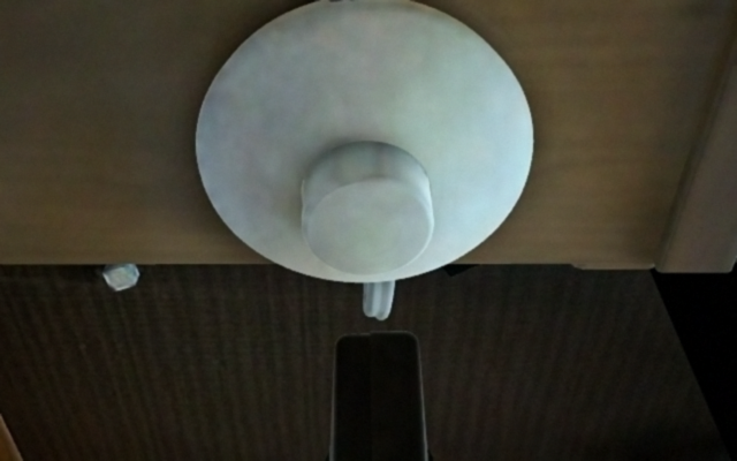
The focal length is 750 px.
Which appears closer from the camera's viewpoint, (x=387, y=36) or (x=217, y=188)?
(x=387, y=36)

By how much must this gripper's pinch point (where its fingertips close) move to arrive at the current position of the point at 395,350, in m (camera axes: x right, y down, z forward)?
(0.002, -0.005, -0.012)

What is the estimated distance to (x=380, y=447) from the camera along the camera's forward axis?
0.096 m

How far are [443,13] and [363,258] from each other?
4.9cm

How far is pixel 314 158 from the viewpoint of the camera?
0.143 meters

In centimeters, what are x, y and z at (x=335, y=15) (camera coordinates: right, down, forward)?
(-0.6, -3.8, 13.5)

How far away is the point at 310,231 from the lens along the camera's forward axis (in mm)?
140

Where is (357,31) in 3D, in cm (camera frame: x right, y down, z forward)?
(-0.2, -3.6, 13.5)

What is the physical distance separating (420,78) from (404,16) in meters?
0.011

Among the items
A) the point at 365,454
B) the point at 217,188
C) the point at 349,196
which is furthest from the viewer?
the point at 217,188

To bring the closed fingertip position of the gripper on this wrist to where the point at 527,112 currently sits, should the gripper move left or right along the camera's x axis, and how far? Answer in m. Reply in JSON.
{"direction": "right", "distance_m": 0.030}

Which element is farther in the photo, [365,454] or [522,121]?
[522,121]

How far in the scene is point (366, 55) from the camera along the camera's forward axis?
135 millimetres

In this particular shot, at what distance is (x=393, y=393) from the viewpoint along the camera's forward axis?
4.05 inches

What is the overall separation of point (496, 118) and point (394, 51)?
2.5 cm

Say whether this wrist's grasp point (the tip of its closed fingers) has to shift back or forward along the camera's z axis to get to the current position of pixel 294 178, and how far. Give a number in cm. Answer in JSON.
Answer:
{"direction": "forward", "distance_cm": 2.6}

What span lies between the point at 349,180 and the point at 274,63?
26 millimetres

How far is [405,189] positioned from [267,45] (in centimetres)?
3.7

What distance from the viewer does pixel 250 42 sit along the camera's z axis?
0.457 ft

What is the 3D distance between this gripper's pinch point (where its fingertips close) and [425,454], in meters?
0.024

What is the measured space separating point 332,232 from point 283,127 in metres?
0.022

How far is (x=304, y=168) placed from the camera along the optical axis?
0.145 m

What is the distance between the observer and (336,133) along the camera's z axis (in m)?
0.140

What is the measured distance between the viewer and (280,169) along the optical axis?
0.479ft

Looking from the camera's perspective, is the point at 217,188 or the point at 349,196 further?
the point at 217,188

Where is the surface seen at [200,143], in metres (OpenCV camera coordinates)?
(-0.034, -0.017, 0.152)

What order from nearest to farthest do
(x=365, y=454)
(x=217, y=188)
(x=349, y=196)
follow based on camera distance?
(x=365, y=454) → (x=349, y=196) → (x=217, y=188)
